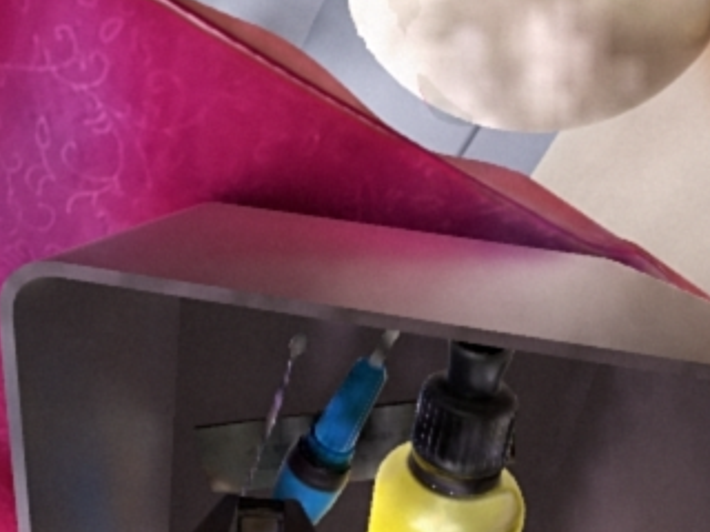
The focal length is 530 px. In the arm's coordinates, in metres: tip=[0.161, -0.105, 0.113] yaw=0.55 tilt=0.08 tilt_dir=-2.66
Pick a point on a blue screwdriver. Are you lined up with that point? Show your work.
Blue screwdriver: at (311, 453)
Where the gripper would land: (280, 428)
Offset right in the image ≈ 0.010 m
Offset up in the image ≈ 0.002 m
Image right, in the arm's axes = (cos(yaw), sin(yaw)) = (cos(0.55), sin(0.55)) = (0.853, 0.523)
Image up, in the arm's axes = (-sin(yaw), cos(yaw)) = (-0.523, 0.853)
Move = offset right × image right + offset up × image up = 0.010 × (0.853, 0.523) + 0.002 × (-0.523, 0.853) = (0.007, 0.007) m
Goal = tip + move = (0.161, -0.105) + (0.007, 0.007) = (0.168, -0.098) m
Length of the move = √(0.007² + 0.007²) = 0.010 m
Lined up (within 0.02 m)? 0.010 < 0.02, so yes
